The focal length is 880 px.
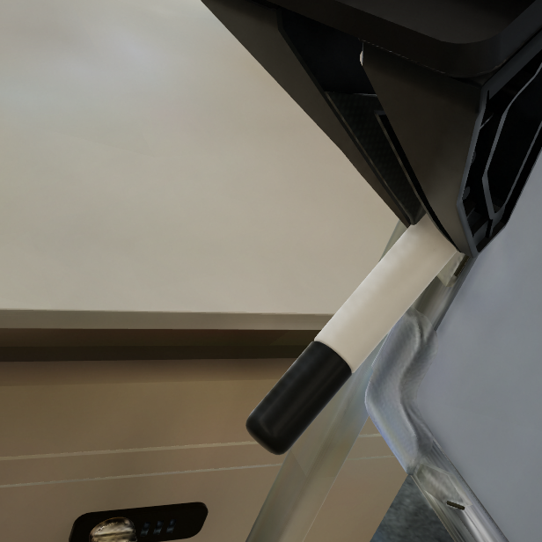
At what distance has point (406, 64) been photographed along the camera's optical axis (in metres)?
0.121

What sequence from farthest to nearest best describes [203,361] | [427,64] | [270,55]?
1. [203,361]
2. [270,55]
3. [427,64]

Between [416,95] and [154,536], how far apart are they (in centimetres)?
41.2

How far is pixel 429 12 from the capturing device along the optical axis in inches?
4.56

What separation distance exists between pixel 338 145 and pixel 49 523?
348 mm

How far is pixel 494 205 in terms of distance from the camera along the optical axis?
184 millimetres

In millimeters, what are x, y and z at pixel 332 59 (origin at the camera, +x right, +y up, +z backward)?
(10, 36, -148)

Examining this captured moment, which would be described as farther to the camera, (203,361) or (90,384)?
(203,361)

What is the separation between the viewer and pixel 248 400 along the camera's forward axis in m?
0.457

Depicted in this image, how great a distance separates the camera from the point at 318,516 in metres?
0.549

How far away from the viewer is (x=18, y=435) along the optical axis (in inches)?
16.13

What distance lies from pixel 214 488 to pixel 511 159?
0.354 metres

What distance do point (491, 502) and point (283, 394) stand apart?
142mm

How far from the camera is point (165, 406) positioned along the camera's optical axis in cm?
43.6

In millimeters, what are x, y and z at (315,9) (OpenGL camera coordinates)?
(6, 37, -126)

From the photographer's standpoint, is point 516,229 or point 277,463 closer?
point 516,229

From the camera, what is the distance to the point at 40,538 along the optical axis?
1.512ft
